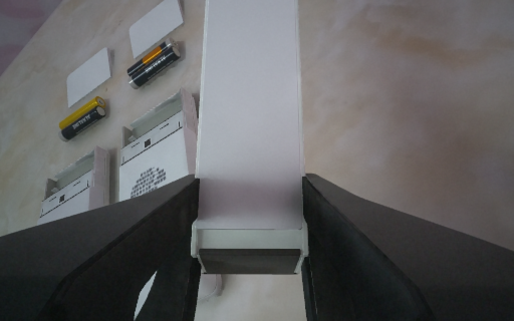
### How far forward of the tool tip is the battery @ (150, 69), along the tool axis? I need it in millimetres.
Something like 194 millimetres.

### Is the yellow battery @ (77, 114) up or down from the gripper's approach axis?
In the tool frame, pointing straight at the yellow battery @ (77, 114) requires the gripper to move down.

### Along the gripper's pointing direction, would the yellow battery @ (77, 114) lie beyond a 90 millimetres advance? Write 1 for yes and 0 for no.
1

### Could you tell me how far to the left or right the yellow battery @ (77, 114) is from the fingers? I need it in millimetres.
Something like 140 millimetres left.

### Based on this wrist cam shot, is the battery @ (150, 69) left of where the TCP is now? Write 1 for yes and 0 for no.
1

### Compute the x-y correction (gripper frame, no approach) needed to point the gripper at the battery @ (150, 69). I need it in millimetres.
Move the gripper 76 millimetres left and 17 millimetres down.

